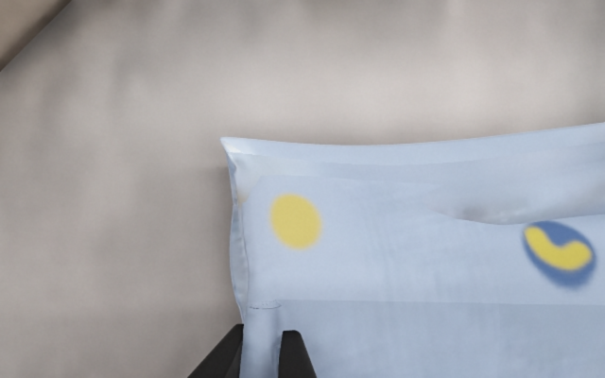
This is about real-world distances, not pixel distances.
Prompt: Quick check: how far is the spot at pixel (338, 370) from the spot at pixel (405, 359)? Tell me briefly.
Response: ~0.7 inches

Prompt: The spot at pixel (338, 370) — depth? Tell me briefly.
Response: Close to 3.1 inches.

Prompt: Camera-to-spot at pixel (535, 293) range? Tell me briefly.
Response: Looks like 3.3 inches.

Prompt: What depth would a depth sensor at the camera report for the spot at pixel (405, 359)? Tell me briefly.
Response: Somewhere near 3.2 inches.

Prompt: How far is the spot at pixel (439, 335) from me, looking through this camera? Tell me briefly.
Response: The spot at pixel (439, 335) sits about 3.2 inches away.

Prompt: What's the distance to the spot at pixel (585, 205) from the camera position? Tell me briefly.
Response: Somewhere near 3.7 inches.

